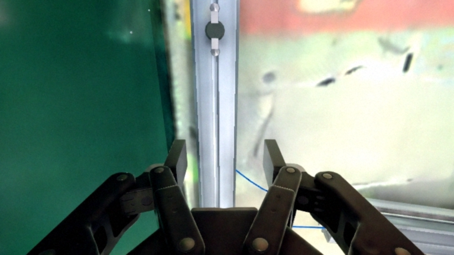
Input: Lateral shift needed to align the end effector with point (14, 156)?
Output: 19.5 cm left
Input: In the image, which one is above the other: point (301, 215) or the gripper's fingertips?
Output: The gripper's fingertips
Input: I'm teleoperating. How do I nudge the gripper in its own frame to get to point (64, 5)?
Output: 11.8 cm left, 10.1 cm up, 3.5 cm forward
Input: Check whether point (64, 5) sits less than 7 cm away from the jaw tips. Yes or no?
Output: No
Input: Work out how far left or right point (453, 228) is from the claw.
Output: 20.7 cm right
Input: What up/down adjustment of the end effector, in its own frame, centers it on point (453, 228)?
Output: 8.3 cm down
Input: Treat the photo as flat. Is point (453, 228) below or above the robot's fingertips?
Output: Below
